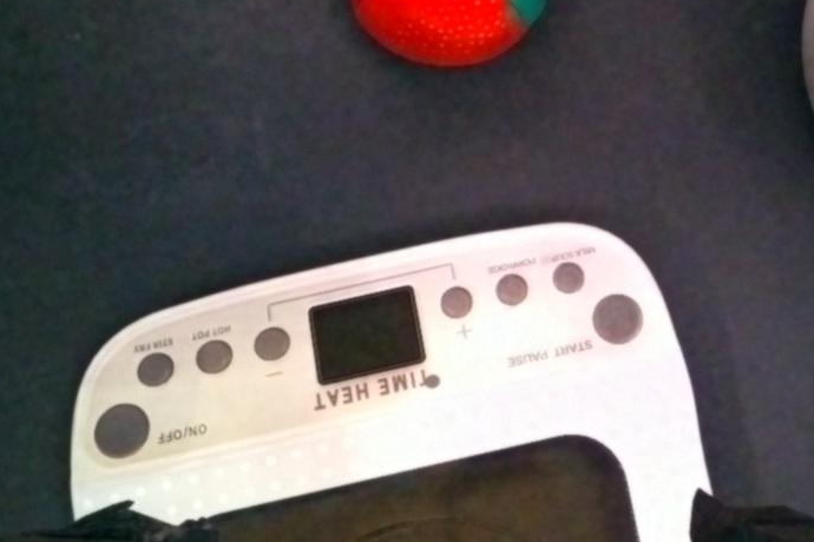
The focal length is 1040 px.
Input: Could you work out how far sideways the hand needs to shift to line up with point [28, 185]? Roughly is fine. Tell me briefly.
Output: Maybe 13 centimeters to the left.
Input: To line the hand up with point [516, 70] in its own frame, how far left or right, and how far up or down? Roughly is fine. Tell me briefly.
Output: Go 1 centimeter to the right and 6 centimeters up.
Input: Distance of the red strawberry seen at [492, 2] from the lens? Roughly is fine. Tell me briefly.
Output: I'd estimate 25 centimeters.
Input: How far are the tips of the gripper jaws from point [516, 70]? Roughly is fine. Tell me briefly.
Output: Close to 17 centimeters.
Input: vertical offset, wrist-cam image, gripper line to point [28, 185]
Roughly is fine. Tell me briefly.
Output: Target offset 3 centimeters up.
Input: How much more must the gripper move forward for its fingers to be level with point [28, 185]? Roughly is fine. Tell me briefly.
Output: Estimated 15 centimeters.
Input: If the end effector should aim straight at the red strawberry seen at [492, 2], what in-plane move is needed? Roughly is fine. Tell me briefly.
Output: Correction is 0 centimeters to the right and 8 centimeters up.
